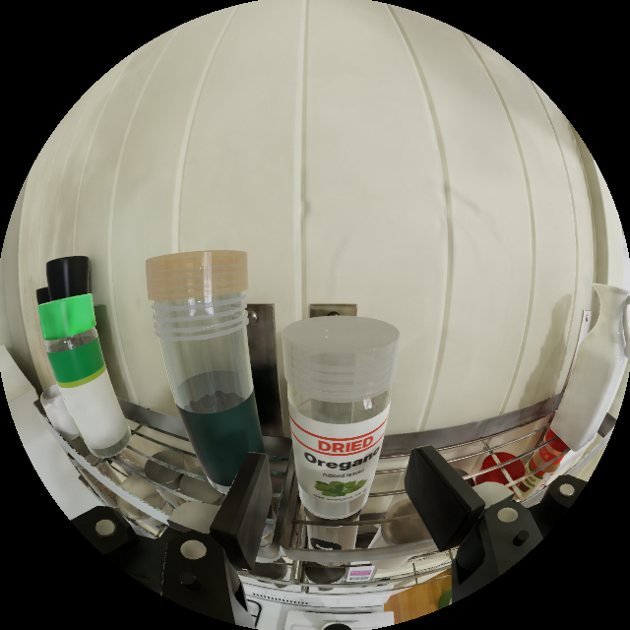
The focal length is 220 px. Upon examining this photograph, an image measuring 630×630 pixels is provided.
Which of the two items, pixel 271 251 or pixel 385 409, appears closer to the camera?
pixel 385 409

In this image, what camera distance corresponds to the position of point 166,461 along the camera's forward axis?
0.14 m

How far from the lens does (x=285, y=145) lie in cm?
10.1

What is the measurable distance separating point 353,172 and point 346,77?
0.08 m

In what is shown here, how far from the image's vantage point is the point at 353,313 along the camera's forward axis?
118 mm

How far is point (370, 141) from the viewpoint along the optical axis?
97 mm

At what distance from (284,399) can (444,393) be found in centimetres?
10.9

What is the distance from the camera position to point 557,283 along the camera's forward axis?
102mm

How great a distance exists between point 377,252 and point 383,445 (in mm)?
132

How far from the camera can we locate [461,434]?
0.430ft

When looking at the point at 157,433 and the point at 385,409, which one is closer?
the point at 385,409

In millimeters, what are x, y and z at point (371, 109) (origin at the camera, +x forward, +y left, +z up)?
(91, -35, 127)

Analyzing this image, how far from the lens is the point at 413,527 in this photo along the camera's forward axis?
0.09 meters

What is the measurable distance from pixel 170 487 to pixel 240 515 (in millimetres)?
174

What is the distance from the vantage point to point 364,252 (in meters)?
0.11

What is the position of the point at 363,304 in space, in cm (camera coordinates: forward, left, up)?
(11.9, -2.7, 0.6)

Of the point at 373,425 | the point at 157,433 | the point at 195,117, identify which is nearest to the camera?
the point at 373,425
